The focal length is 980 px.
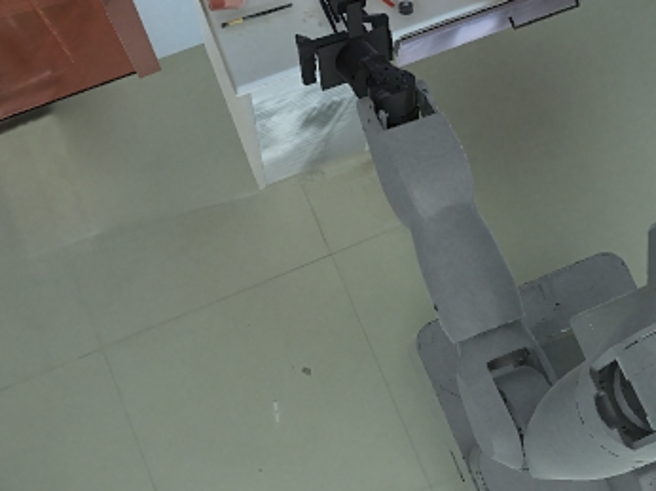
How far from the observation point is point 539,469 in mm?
1098

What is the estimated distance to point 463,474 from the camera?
2.161 meters

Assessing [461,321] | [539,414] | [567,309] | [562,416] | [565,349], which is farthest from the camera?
[567,309]

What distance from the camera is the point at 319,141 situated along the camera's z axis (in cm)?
219.0

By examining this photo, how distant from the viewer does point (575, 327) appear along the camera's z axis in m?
1.545

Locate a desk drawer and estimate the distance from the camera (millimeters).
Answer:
(497, 21), 1817 millimeters

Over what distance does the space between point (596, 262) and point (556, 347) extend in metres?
0.445

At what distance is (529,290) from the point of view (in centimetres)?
213.9

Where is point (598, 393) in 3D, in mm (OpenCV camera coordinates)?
(243, 133, 881)

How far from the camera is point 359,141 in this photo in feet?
7.596

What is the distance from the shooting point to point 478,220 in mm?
1205

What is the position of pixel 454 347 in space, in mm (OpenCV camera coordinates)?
(272, 221, 2112)

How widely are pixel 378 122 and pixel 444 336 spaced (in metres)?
0.974

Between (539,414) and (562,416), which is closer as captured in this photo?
(562,416)

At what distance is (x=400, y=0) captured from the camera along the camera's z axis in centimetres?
172.4

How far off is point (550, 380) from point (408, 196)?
0.278 m

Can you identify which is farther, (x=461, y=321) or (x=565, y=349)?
(x=565, y=349)

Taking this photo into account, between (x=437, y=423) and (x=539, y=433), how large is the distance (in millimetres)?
1253
